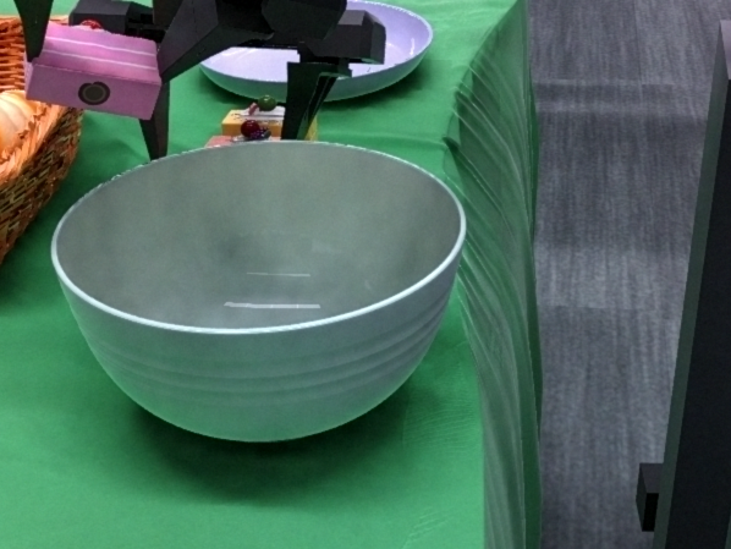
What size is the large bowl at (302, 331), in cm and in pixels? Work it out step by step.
True span ≈ 17.3 cm
Opposite edges: (63, 291), (451, 291)
Apparent span = 451 - 63 = 388 px
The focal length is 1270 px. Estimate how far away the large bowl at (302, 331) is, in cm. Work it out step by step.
Distance = focal length · true span / apparent span = 1270 · 17.3 / 388 = 56.6 cm
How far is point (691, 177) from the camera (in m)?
2.414
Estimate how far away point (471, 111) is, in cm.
99.1
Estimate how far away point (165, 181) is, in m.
0.687
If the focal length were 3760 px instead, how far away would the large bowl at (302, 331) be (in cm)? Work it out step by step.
Distance = focal length · true span / apparent span = 3760 · 17.3 / 388 = 167.6 cm
